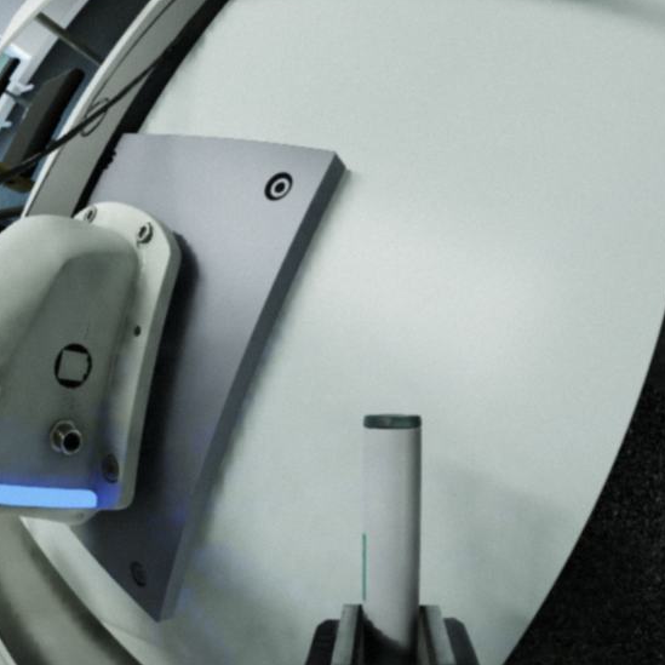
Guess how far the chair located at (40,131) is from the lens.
113 cm
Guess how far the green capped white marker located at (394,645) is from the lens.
10 cm
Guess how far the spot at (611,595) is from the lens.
62 cm
